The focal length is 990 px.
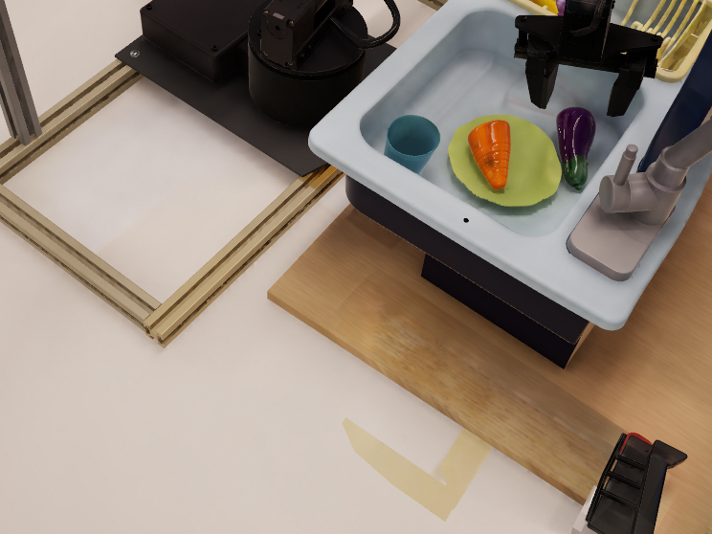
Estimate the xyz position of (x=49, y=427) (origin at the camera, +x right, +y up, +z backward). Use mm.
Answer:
(-221, -115, -704)

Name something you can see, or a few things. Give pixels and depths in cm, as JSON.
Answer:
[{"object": "orange carrot", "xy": [491, 153], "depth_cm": 71.6}, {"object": "purple eggplant", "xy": [568, 122], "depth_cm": 74.0}, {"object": "yellow dish rack", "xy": [697, 31], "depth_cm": 80.7}]

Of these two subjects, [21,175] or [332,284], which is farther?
[21,175]

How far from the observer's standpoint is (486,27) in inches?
30.92

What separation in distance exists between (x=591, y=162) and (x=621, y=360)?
0.15 m

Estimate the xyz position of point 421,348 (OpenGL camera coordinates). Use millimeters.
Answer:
(49, -62, -750)

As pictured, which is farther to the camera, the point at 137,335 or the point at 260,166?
the point at 260,166

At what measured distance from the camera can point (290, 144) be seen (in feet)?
2.76

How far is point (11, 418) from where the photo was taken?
70.6cm

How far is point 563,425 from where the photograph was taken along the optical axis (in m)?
0.72

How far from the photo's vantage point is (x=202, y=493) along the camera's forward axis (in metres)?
0.68

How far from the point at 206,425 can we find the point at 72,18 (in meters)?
0.46

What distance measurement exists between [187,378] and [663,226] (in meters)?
0.35

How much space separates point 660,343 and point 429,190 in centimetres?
24.1

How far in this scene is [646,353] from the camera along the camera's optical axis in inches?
29.94

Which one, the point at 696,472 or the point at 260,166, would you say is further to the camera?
the point at 260,166

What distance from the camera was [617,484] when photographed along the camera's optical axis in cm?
67.0

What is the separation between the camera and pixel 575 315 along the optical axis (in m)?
0.65
